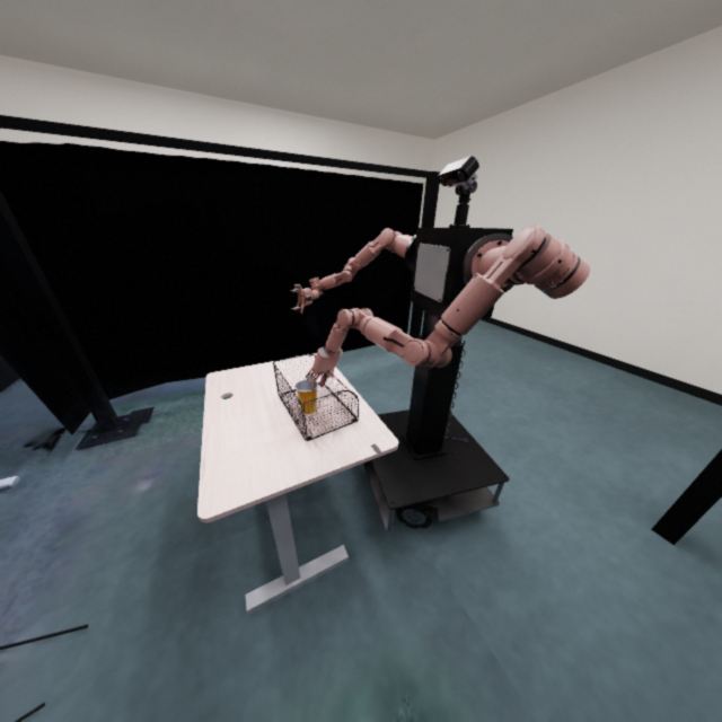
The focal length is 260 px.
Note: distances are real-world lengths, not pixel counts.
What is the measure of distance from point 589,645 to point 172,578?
1596mm

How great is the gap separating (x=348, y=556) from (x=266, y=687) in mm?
429

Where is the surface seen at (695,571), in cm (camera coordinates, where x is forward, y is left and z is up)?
(112.3, -144.6, -91.0)

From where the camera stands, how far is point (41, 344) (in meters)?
1.499

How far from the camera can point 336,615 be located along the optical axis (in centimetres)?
97.7

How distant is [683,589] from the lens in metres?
1.065

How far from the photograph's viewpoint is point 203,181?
5.221 ft

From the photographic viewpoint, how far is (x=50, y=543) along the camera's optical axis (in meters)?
1.182

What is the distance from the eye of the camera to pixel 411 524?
125.1cm

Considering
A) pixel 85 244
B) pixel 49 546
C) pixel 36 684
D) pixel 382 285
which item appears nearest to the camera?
pixel 36 684

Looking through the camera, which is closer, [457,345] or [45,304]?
[457,345]

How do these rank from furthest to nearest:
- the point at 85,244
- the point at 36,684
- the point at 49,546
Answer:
the point at 85,244, the point at 49,546, the point at 36,684

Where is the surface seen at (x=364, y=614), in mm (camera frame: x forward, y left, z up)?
(981, -15, -956)

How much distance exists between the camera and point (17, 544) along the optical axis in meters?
1.175

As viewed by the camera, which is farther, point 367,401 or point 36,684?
point 367,401

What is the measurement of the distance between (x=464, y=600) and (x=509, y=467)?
2.694 ft

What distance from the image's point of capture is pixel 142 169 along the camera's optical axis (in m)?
1.467

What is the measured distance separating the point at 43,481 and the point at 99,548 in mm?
708

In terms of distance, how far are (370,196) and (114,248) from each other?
175.4 cm

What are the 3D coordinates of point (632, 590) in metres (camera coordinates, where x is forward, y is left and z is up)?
(1.059, -1.106, -0.936)

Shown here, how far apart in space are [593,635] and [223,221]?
8.828ft

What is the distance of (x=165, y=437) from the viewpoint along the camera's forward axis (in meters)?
1.783
